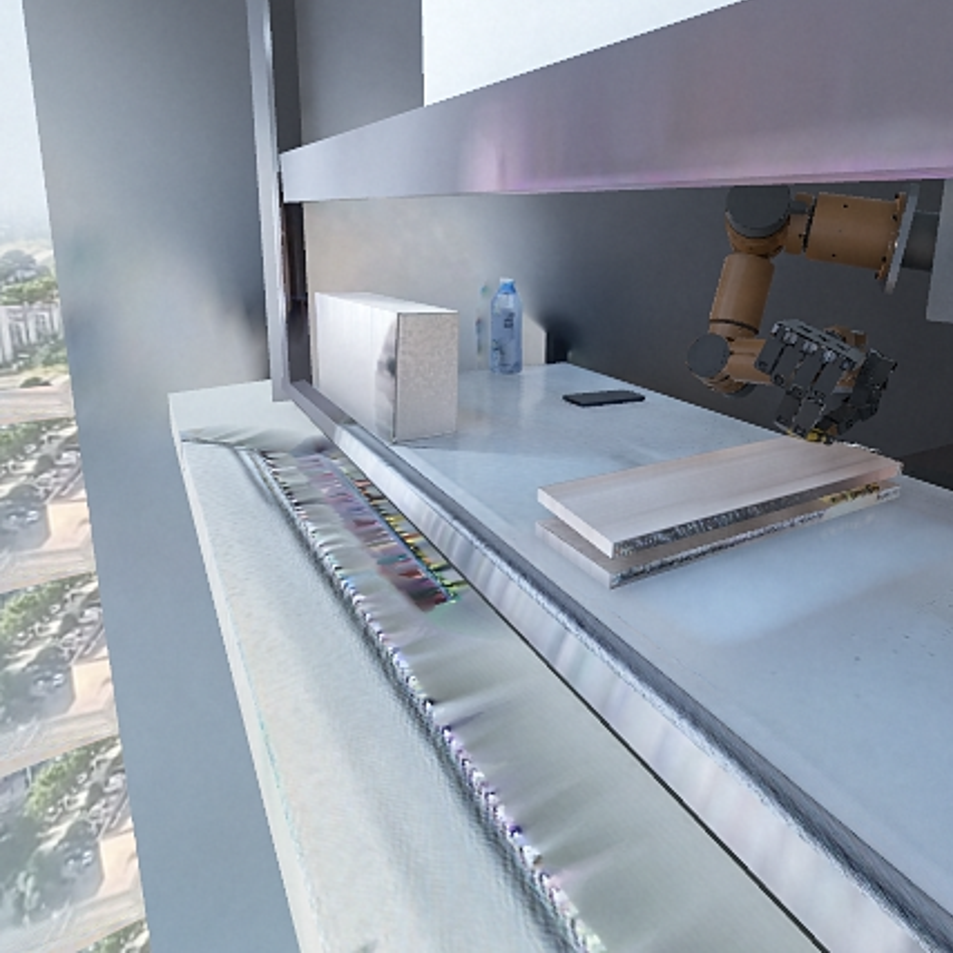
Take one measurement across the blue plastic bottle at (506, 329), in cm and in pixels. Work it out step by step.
Real size ≈ 24.3 cm
Endpoints: (505, 374), (508, 279)
Size in pixels = sqrt((508 - 505)^2 + (374 - 279)^2) = 95 px
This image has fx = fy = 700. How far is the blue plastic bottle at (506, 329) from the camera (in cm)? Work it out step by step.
Depth = focal length * real size / size in pixels = 700 * 24.3 / 95 = 179.1 cm
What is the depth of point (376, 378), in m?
1.254
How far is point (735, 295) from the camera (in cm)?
143.8
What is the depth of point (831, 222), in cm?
133.1
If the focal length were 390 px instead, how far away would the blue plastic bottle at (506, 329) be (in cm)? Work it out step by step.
Depth = focal length * real size / size in pixels = 390 * 24.3 / 95 = 99.8 cm
